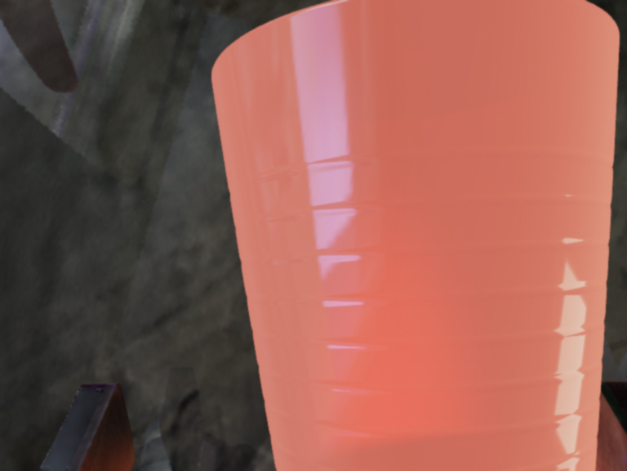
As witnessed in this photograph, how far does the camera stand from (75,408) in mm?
102

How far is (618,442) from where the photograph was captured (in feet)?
0.326

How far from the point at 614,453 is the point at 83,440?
0.290 ft

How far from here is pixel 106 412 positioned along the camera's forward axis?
0.335ft

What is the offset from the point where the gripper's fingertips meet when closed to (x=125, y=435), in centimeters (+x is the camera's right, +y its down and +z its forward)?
(-4.4, 1.1, -1.2)

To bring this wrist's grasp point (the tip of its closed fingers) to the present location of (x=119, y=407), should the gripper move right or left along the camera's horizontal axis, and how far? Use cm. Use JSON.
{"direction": "left", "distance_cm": 4.4}

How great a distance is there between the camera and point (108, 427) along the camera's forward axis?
0.338 feet

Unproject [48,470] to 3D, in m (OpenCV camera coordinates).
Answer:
(-0.040, 0.036, 0.091)

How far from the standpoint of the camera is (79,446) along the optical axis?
95mm

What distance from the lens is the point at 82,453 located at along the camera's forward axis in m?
0.093

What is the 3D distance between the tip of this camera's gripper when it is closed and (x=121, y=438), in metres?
0.047

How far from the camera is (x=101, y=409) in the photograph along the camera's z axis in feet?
0.335

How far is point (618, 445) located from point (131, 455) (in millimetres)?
89

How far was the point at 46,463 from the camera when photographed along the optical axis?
9.2 centimetres

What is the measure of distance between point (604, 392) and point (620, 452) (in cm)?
1.0

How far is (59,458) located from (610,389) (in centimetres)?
9.4

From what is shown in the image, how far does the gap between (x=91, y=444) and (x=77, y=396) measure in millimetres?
12

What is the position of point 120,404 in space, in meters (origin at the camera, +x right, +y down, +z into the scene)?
(-0.036, 0.031, 0.109)

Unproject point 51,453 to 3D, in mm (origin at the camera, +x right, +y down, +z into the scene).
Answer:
(-41, 34, 94)

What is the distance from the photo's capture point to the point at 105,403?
0.338 feet
